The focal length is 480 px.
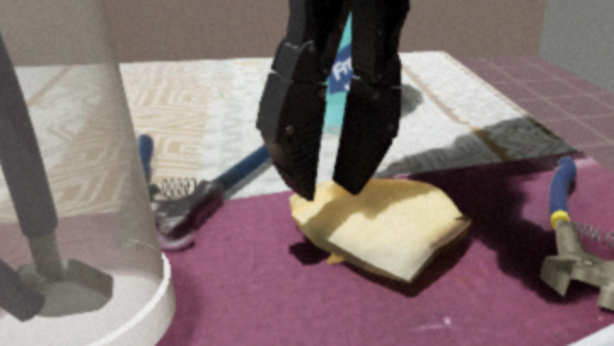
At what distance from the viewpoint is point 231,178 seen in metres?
0.418

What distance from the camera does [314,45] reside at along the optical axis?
269mm

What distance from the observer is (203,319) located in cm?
30.0

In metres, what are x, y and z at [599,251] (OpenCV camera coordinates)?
(0.209, 0.058, 0.304)

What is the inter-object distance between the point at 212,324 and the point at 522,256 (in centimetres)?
20.0

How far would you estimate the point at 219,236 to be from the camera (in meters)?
0.371

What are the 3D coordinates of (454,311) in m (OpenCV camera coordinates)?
(0.089, 0.084, 0.276)

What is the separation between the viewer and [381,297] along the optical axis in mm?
295

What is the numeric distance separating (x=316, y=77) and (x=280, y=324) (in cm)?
14.1

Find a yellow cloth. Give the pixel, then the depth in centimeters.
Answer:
(350, 225), 32.6 centimeters

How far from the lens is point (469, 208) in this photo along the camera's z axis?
0.369 m

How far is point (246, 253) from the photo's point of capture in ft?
1.148

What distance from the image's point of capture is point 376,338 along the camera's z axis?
0.878ft
